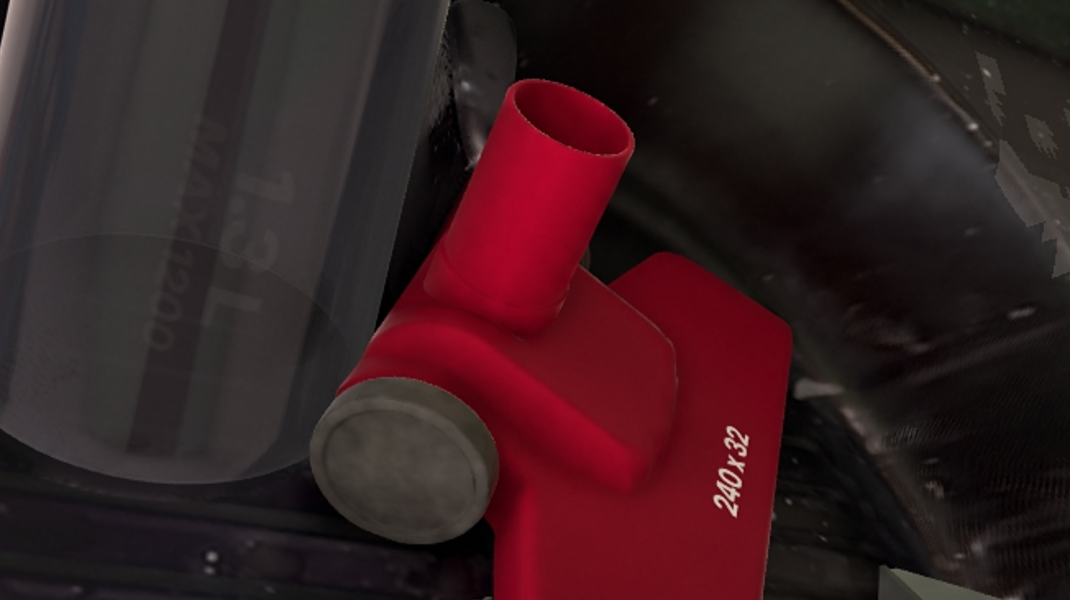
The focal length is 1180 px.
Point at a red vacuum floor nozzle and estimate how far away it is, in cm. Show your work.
Position in the image: (524, 351)
Endpoints: (382, 323), (769, 543)
Size in the image = √((769 - 382)² + (543 - 323)²) = 445 px
Real size ≈ 14.2 cm
Distance = focal length × real size / size in the image = 1180 × 14.2 / 445 = 37.7 cm
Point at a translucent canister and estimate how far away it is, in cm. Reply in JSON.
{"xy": [205, 331], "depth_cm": 29.5}
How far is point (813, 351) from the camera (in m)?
0.527
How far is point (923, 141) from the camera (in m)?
0.504
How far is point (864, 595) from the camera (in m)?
0.431
